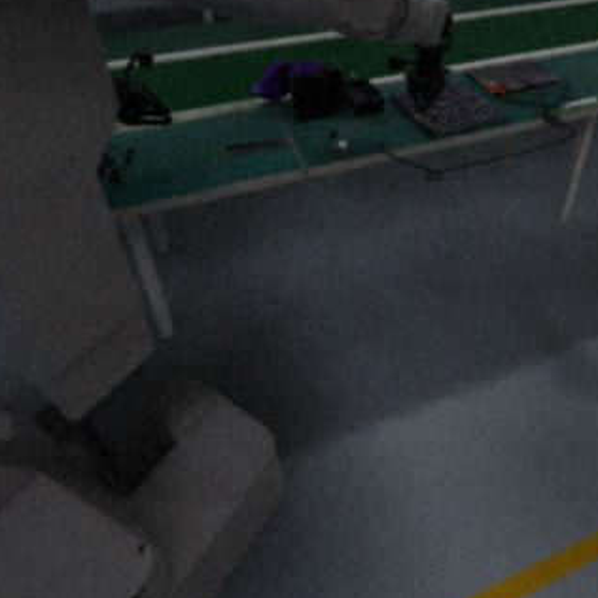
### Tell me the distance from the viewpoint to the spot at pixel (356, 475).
55.6 inches

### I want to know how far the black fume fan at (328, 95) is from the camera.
42.7 inches

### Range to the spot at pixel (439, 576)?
50.1 inches

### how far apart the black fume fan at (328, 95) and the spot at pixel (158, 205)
18.0 inches

